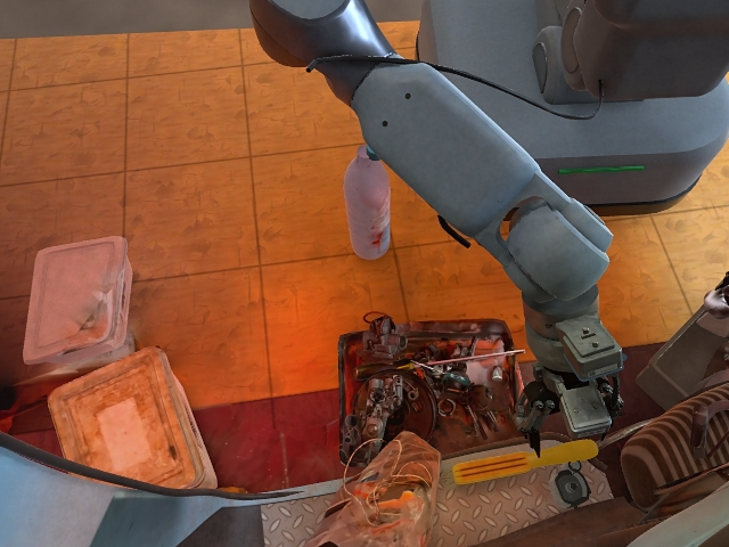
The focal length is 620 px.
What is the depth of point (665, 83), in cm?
89.9
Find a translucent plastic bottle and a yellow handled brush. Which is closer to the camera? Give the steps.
Translucent plastic bottle: pixel (363, 237), depth ≈ 119.8 cm
Yellow handled brush: pixel (500, 470), depth ≈ 82.3 cm
Comparison: 82.3 < 119.8
Answer: yellow handled brush
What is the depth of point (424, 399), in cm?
114.1
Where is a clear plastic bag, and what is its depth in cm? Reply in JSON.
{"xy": [363, 506], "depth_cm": 79.1}
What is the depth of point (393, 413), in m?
1.145
